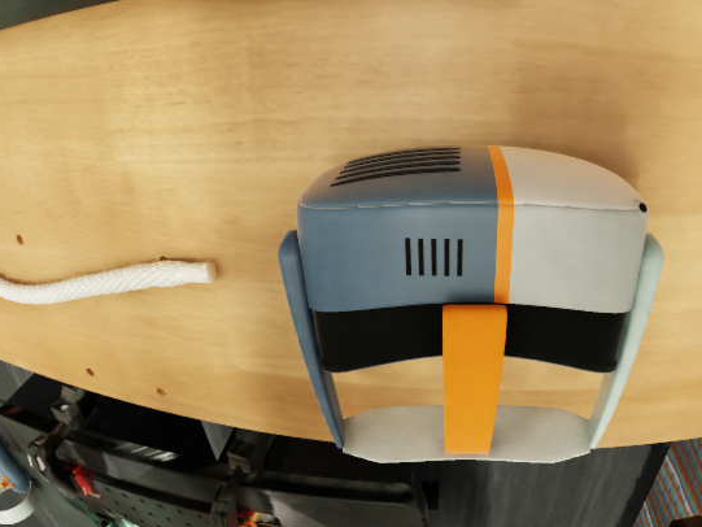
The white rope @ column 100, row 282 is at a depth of 334 millimetres.
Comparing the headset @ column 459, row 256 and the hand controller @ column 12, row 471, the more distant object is the hand controller.
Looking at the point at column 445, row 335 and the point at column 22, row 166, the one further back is the point at column 22, row 166.
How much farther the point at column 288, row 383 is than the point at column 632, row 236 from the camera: 180 millimetres.
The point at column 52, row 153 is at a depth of 314 millimetres.
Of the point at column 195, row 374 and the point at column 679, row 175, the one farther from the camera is the point at column 195, row 374.
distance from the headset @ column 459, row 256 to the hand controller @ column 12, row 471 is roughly 715 millimetres
